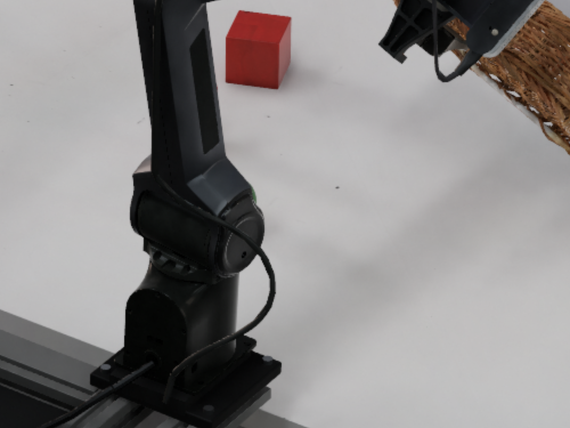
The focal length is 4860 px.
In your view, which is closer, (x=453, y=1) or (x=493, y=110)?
(x=453, y=1)

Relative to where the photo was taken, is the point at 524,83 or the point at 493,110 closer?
the point at 524,83

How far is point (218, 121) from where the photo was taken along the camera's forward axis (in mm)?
3777

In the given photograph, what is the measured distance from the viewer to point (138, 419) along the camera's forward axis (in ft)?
12.809

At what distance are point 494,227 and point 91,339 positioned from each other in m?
0.385

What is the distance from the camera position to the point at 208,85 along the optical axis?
12.292 ft

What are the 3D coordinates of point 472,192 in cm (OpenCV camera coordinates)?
(16.4, -1.9, 425.2)

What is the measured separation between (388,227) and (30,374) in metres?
0.424

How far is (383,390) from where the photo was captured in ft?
13.109

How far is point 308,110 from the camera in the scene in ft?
14.320

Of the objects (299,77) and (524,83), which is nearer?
(524,83)

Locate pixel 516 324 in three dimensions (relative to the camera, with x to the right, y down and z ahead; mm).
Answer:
(195, 93, 4079)

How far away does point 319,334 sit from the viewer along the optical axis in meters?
4.064

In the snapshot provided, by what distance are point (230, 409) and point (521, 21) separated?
1.320 ft

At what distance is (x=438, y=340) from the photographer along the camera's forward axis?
159.77 inches

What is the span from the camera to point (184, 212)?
381.6cm

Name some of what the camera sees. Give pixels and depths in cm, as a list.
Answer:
- brown wicker basket (537, 51): 405.5 cm
- red cube (268, 39): 437.2 cm

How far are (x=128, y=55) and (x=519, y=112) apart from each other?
1.200 feet
